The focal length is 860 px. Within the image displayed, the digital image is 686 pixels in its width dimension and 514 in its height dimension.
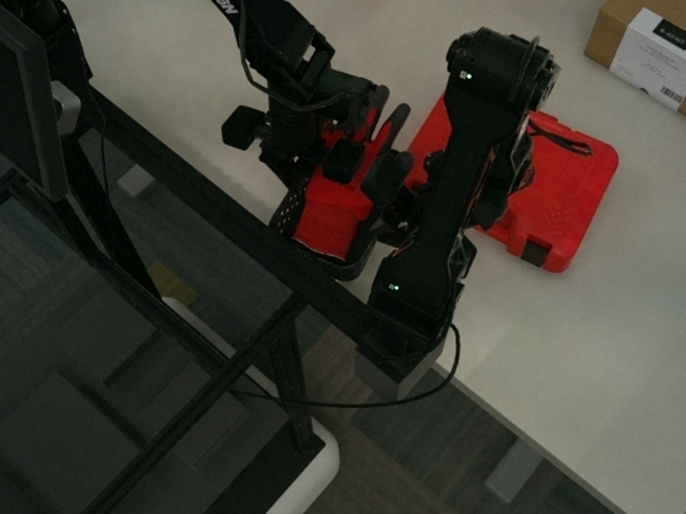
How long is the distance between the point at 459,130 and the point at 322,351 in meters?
1.299

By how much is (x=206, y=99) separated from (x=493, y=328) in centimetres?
58.8

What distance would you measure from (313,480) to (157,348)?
0.442 metres

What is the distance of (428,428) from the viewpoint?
191.9 cm

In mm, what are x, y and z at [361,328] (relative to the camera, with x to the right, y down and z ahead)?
(22, 84, 1016)

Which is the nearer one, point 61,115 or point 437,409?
point 61,115

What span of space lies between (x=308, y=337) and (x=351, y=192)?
0.889 metres

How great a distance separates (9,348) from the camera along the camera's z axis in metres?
2.009

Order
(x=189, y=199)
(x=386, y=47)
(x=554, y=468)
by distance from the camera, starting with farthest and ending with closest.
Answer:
(x=554, y=468) > (x=386, y=47) > (x=189, y=199)

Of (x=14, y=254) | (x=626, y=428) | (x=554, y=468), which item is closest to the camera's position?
(x=626, y=428)

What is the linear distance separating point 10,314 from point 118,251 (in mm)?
730

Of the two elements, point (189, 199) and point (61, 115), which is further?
point (189, 199)

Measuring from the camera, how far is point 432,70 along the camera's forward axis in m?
1.416

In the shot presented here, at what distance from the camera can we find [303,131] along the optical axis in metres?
1.073

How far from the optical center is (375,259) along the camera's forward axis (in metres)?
1.273

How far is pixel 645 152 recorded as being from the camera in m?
1.346

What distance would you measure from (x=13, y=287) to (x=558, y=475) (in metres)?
1.337

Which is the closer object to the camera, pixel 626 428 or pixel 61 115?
pixel 61 115

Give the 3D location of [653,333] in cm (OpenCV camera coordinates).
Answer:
(43.9, 10.8, 122.0)

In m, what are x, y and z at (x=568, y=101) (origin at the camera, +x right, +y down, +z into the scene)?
(0.363, -0.251, 1.388)

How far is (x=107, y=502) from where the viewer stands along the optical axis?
0.954 meters

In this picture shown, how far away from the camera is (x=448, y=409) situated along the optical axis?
193.6 cm

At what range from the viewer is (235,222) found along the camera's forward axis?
1082 millimetres
